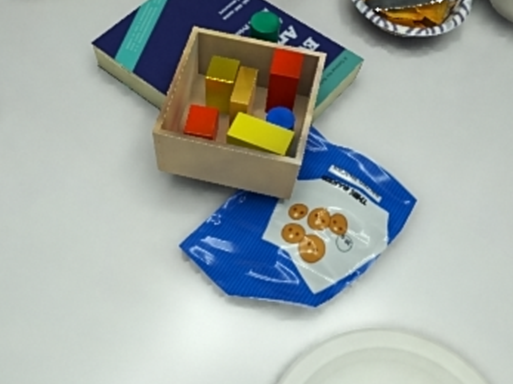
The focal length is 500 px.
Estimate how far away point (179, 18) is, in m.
0.573
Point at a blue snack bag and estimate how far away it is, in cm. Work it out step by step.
Pixel: (299, 260)
Opposite edges: (231, 295), (375, 162)
Apparent size = sqrt((375 - 231)^2 + (295 - 162)^2) = 196 px
True size ≈ 19.7 cm
Distance from the camera = focal length * true size / apparent size = 500 * 19.7 / 196 = 50.3 cm
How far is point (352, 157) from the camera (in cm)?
50.5
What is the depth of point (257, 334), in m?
0.462
